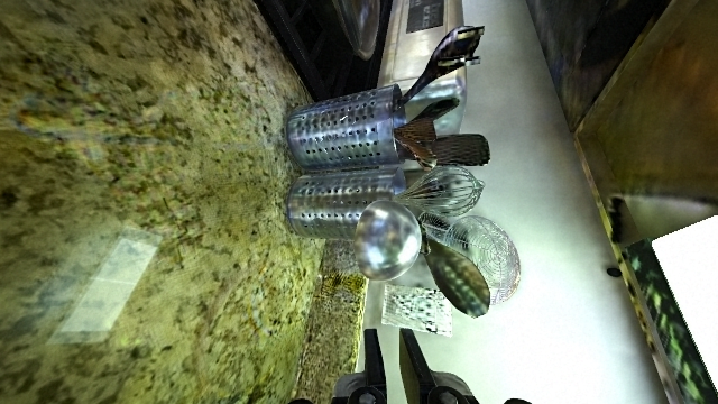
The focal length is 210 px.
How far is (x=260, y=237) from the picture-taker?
1.007ft

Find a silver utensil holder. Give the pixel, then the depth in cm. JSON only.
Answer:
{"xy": [331, 115], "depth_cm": 32.4}

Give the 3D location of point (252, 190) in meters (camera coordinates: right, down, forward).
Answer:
(-0.146, -0.016, 0.296)

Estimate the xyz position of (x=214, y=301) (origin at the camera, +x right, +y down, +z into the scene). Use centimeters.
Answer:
(-16.4, 11.3, 24.4)

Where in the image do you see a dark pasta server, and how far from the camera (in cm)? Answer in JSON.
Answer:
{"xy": [469, 36], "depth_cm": 30.0}

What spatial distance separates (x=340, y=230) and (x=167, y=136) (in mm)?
224

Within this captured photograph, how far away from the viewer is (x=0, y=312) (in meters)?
0.127

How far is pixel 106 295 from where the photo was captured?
16.7 cm

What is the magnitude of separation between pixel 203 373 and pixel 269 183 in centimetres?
23.4

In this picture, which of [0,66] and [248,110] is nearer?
[0,66]

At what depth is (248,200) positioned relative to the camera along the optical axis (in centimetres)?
28.9

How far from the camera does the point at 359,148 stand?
323 millimetres

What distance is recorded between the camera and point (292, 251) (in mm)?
368

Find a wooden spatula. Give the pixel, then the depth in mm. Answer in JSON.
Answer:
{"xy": [423, 125], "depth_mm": 330}

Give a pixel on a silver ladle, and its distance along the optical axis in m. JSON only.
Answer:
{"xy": [387, 258], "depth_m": 0.194}

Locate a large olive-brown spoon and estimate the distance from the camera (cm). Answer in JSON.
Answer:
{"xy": [450, 267], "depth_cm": 26.9}

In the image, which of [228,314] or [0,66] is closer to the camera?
[0,66]

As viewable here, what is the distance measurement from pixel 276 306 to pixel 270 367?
0.277ft

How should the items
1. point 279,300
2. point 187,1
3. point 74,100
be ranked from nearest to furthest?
point 74,100 → point 187,1 → point 279,300

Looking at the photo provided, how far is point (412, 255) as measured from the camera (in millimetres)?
206

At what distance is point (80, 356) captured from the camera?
0.507 ft

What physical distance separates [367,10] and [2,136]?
0.447m

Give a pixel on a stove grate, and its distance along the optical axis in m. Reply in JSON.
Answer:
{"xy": [286, 24], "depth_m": 0.334}
